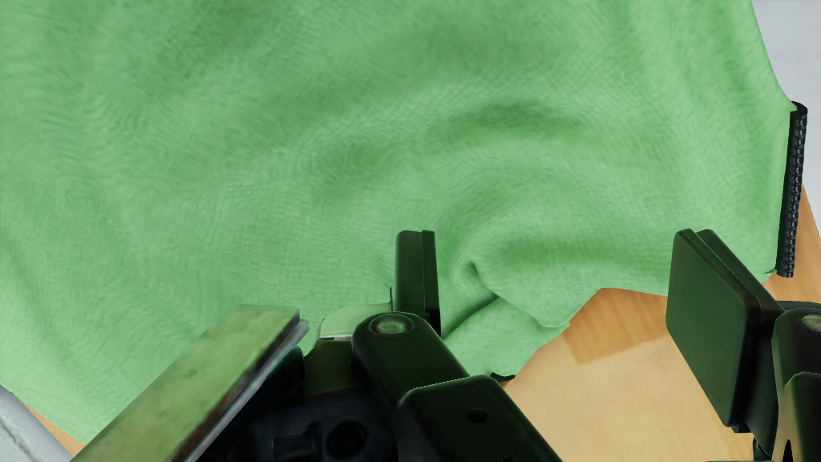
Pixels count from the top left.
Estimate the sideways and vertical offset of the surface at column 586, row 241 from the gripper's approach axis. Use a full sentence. The sideways and vertical offset from the gripper's axis to the surface at column 586, row 241 is 2.2 centimetres right and 2.3 centimetres down.
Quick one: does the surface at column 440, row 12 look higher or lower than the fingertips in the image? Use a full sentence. The surface at column 440, row 12 is higher in the image.
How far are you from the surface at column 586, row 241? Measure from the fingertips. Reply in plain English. Distance from the fingertips to the surface at column 586, row 241: 7.4 centimetres.
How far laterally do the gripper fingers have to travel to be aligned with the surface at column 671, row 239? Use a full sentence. The lateral shift required before the jaws line up with the surface at column 671, row 239 is 4.5 centimetres right.
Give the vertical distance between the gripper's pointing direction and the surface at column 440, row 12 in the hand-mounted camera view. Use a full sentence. For the arm to point straight at the surface at column 440, row 12, its up/down shift in the gripper's own frame is 4.0 centimetres up.
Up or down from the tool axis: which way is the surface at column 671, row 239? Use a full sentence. For pointing at the surface at column 671, row 239, the required vertical shift in the end effector's frame is down.
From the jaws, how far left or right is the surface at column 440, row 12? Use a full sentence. In the left-right direction, the surface at column 440, row 12 is displaced from the claw by 1.9 centimetres left.
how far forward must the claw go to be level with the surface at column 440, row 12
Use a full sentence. For the fingertips to be even with the surface at column 440, row 12, the arm must advance 6.0 centimetres.
